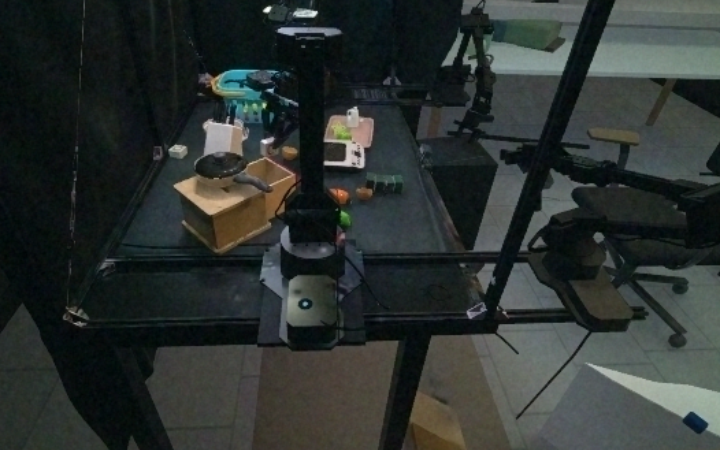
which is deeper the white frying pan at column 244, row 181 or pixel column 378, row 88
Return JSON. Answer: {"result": "pixel column 378, row 88"}
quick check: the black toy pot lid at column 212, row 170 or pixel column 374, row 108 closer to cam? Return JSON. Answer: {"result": "black toy pot lid at column 212, row 170"}
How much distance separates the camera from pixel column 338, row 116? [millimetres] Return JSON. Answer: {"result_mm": 1467}
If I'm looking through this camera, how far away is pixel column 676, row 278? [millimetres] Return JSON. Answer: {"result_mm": 1947}
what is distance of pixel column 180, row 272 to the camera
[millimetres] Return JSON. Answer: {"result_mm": 859}
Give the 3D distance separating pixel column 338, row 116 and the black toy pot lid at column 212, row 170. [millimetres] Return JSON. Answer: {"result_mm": 677}
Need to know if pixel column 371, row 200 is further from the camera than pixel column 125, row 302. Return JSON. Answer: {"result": true}
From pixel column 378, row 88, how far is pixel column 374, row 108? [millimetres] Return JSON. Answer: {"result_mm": 203}
